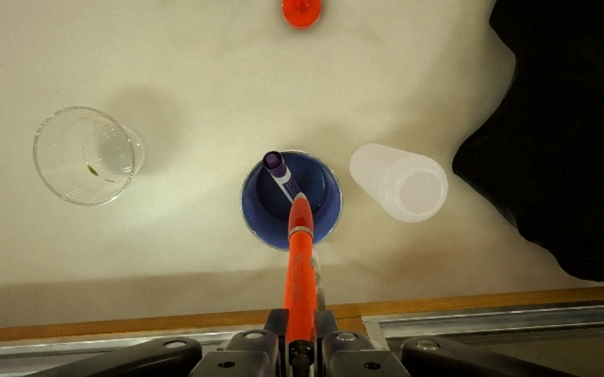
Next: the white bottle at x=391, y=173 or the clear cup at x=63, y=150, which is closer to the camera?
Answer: the white bottle
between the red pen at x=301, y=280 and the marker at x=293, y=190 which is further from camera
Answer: the marker
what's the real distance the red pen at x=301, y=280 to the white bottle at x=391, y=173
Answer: ~145mm
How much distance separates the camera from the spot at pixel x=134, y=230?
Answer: ~426mm
